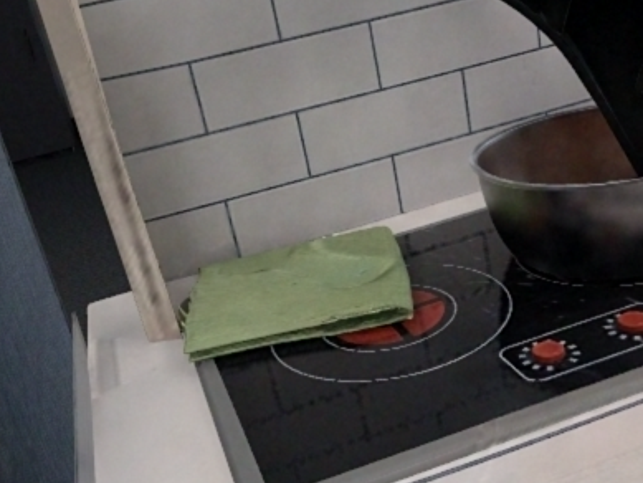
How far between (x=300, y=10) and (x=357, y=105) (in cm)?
5.9

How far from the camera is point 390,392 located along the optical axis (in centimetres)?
30.9

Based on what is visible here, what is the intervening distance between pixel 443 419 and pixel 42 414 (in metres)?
0.52

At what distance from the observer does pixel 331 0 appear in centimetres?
45.1

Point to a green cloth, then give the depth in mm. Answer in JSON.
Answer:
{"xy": [300, 303], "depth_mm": 382}

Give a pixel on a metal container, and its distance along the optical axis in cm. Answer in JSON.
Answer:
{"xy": [569, 197], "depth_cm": 33.2}

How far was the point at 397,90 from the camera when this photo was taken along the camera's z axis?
47.5 cm

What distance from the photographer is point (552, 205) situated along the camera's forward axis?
0.34m

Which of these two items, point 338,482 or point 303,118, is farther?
point 303,118

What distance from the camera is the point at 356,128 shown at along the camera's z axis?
475 millimetres

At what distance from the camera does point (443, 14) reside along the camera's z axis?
18.49 inches

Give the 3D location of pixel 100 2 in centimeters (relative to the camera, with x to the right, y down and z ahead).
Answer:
(-10.7, -11.5, 42.1)

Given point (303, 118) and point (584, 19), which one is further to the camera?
point (303, 118)

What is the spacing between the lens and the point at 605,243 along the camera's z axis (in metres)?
0.34

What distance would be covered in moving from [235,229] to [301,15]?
0.391ft

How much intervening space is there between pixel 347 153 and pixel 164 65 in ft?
0.36

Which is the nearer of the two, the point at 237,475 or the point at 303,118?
the point at 237,475

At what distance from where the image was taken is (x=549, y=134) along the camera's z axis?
0.43 meters

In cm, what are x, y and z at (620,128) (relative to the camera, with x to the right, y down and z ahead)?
(11.9, -4.5, 33.5)
